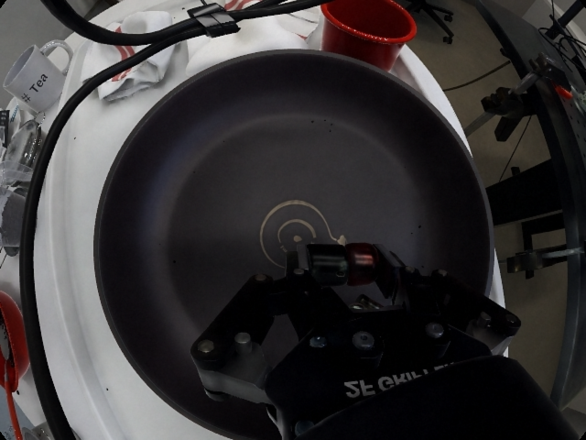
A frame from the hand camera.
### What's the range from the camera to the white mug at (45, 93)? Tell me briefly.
From the lens, the white mug at (45, 93) is about 21.1 centimetres away.

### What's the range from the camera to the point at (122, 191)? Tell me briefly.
From the lens, the point at (122, 191) is about 16.7 centimetres away.

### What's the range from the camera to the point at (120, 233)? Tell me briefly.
From the lens, the point at (120, 233) is about 16.8 centimetres away.

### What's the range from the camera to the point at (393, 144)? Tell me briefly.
From the lens, the point at (393, 144) is about 21.4 centimetres away.

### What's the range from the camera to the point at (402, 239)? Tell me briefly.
From the lens, the point at (402, 239) is about 20.5 centimetres away.

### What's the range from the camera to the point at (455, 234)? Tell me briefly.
From the lens, the point at (455, 234) is about 18.8 centimetres away.

